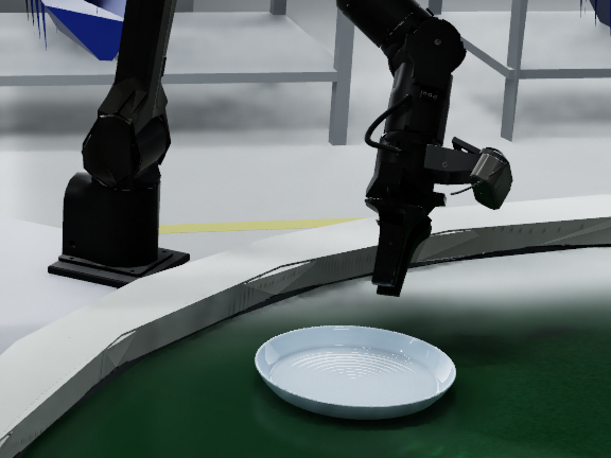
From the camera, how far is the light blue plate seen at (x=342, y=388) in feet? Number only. 5.6
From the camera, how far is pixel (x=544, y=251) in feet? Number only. 6.8
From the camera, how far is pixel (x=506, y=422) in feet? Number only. 5.4
